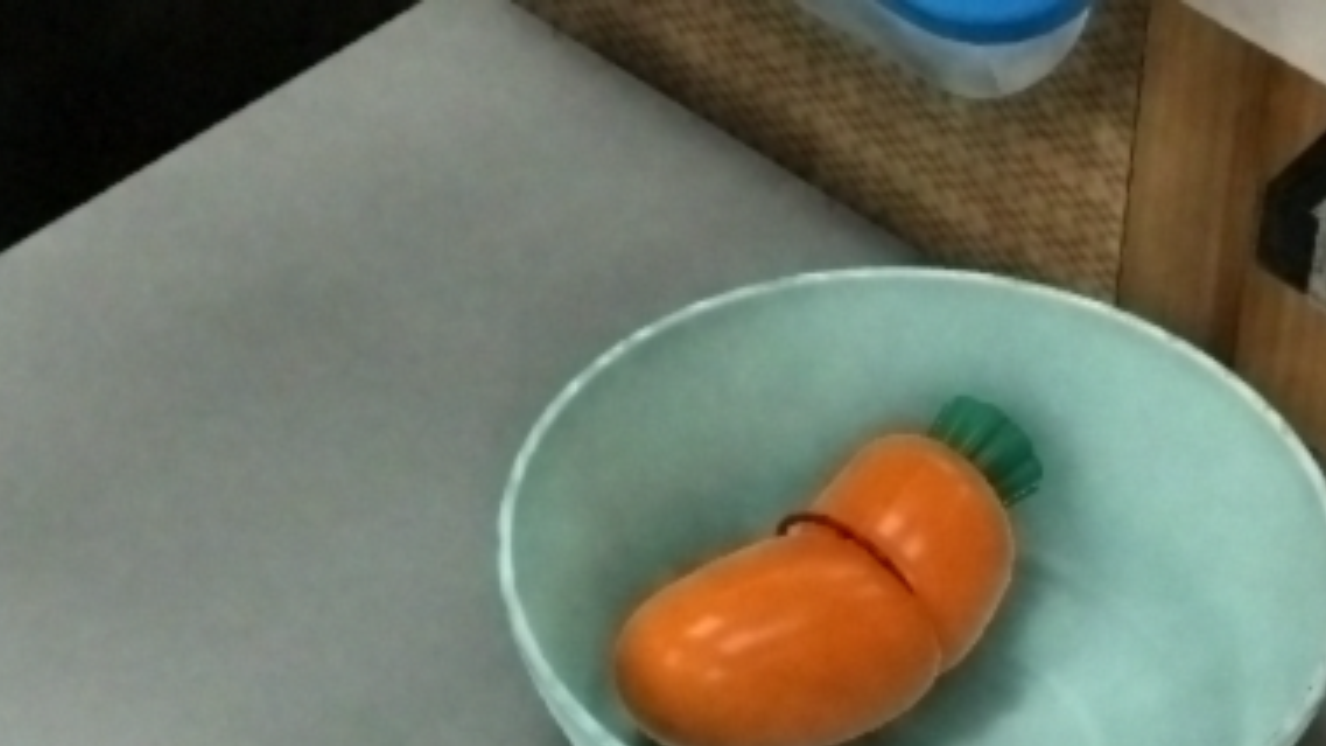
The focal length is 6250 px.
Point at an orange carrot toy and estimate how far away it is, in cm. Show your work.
Position in the image: (816, 646)
Opposite edges: (787, 517), (916, 701)
Apparent size = √((916 - 787)² + (701 - 517)²) = 225 px
True size ≈ 3.5 cm
Distance from the camera = focal length · true size / apparent size = 6250 · 3.5 / 225 = 97.2 cm
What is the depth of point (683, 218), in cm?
106.8
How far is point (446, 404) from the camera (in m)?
1.033
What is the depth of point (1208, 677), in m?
0.975
